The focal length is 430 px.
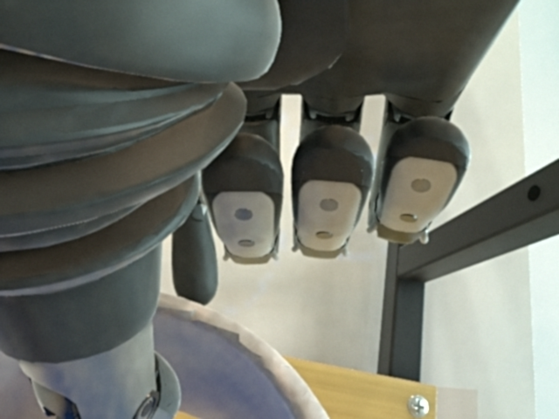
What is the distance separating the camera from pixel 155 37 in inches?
1.04

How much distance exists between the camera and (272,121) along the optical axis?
10.0 cm

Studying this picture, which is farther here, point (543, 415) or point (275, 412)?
point (543, 415)

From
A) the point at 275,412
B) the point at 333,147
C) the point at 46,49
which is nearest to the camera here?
the point at 46,49

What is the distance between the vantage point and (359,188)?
0.069 meters

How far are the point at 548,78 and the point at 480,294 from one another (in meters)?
1.296

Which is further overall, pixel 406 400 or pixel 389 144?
pixel 406 400

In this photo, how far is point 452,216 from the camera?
37.0cm

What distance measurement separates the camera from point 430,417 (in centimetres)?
24.9

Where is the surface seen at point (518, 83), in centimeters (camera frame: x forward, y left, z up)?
(43.9, -24.2, 12.8)

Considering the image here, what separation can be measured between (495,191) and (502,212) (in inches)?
8.11

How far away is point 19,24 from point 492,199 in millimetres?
224

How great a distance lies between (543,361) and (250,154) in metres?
1.206

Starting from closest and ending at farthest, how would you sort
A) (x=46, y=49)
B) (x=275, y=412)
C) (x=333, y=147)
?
(x=46, y=49)
(x=333, y=147)
(x=275, y=412)

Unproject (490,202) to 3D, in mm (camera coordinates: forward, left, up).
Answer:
(214, -104, 4)

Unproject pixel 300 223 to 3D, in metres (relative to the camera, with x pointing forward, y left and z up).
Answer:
(0.078, -0.004, -0.002)

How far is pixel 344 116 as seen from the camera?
112 mm

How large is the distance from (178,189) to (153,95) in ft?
0.055

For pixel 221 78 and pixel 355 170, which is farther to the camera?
pixel 355 170

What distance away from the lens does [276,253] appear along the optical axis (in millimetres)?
97

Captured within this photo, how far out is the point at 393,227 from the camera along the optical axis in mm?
87

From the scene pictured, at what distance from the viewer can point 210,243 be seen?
0.124 m

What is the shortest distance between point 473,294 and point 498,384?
0.068 metres
